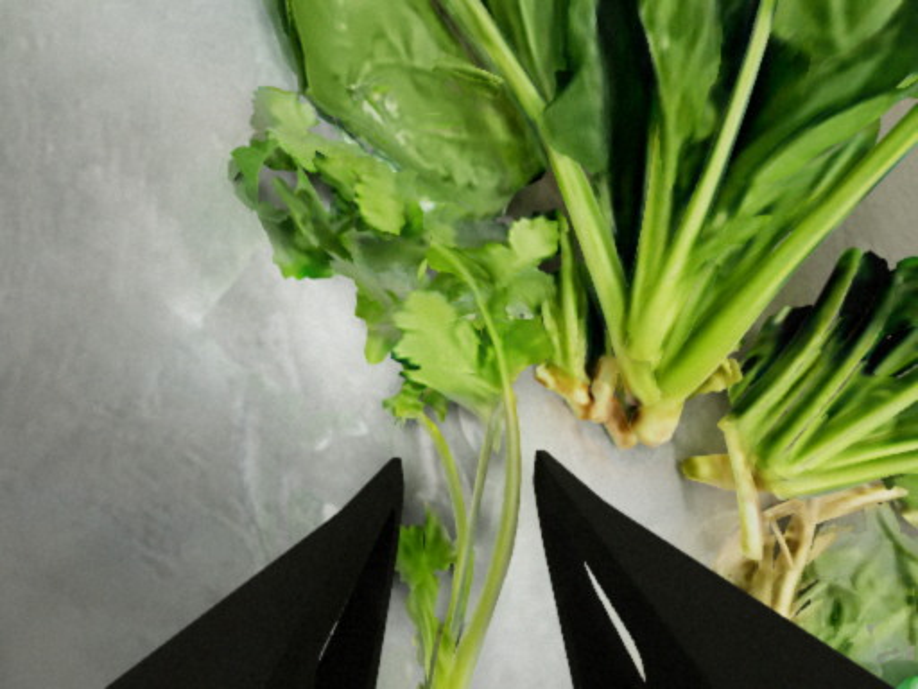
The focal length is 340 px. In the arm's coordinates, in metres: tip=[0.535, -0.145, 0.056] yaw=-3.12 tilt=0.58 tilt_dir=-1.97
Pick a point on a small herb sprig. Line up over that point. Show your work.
Small herb sprig: pixel (382, 214)
Where the gripper would land: (455, 458)
Error right in the image ≈ -0.028 m
Error up in the image ≈ 0.079 m
Image right, in the arm's axes = (cos(yaw), sin(yaw)) = (cos(-3.12), sin(-3.12)) = (-1.000, -0.022)
Image up, in the arm's axes = (-sin(yaw), cos(yaw)) = (0.022, -1.000)
Move = error right × image right + error up × image up = -0.028 × (-1.000, -0.022) + 0.079 × (0.022, -1.000) = (0.030, -0.078) m
Goal = tip + move = (0.535, -0.145) + (0.030, -0.078) = (0.565, -0.223) m
Distance to move = √(0.030² + (-0.078)²) = 0.084 m
Lined up before moving (within 0.02 m)? 0.084 ≥ 0.02, so no
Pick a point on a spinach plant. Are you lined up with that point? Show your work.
Spinach plant: pixel (848, 435)
Where the gripper would land: (455, 458)
Error right in the image ≈ 0.134 m
Error up in the image ≈ 0.008 m
Image right, in the arm's axes = (cos(yaw), sin(yaw)) = (cos(-3.12), sin(-3.12)) = (-1.000, -0.022)
Image up, in the arm's axes = (-sin(yaw), cos(yaw)) = (0.022, -1.000)
Move = error right × image right + error up × image up = 0.134 × (-1.000, -0.022) + 0.008 × (0.022, -1.000) = (-0.134, -0.011) m
Goal = tip + move = (0.535, -0.145) + (-0.134, -0.011) = (0.401, -0.156) m
Distance to move = √((-0.134)² + (-0.011)²) = 0.134 m
Lined up (within 0.02 m)? 0.134 ≥ 0.02, so no
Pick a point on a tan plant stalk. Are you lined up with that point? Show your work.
Tan plant stalk: pixel (800, 546)
Where the gripper would land: (455, 458)
Error right in the image ≈ 0.156 m
Error up in the image ≈ -0.046 m
Image right, in the arm's axes = (cos(yaw), sin(yaw)) = (cos(-3.12), sin(-3.12)) = (-1.000, -0.022)
Image up, in the arm's axes = (-sin(yaw), cos(yaw)) = (0.022, -1.000)
Move = error right × image right + error up × image up = 0.156 × (-1.000, -0.022) + (-0.046) × (0.022, -1.000) = (-0.157, 0.043) m
Goal = tip + move = (0.535, -0.145) + (-0.157, 0.043) = (0.378, -0.102) m
Distance to move = √((-0.157)² + 0.043²) = 0.163 m
Lined up (within 0.02 m)? 0.163 ≥ 0.02, so no
